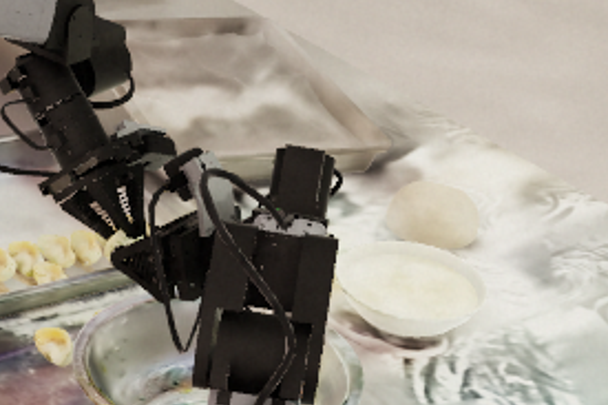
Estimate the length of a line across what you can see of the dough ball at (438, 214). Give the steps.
Actual size ≈ 11.9 cm
Edges: (389, 205), (479, 223)
Size in the image = √((479 − 389)² + (223 − 205)²) = 92 px
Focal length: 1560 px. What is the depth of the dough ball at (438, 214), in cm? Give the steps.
Distance from the camera = focal length × actual size ÷ size in the image = 1560 × 11.9 ÷ 92 = 201.8 cm
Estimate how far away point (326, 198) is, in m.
1.439
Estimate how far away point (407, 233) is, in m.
2.002
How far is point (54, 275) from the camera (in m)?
1.777
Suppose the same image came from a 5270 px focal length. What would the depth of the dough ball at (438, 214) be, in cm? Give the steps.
Distance from the camera = focal length × actual size ÷ size in the image = 5270 × 11.9 ÷ 92 = 681.7 cm
